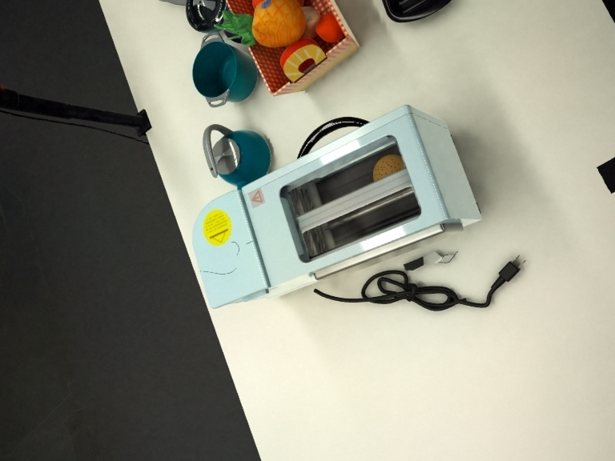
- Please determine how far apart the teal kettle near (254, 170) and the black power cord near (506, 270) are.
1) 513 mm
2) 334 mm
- 1
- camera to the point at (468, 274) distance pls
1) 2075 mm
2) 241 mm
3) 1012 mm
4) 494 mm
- 3
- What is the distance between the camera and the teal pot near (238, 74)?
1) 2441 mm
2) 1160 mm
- 2
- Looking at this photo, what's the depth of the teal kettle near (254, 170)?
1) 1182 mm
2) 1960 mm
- 1
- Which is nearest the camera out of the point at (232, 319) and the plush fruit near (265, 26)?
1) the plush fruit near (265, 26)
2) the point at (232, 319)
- 1
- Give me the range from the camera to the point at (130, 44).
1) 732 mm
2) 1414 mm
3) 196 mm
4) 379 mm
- 2
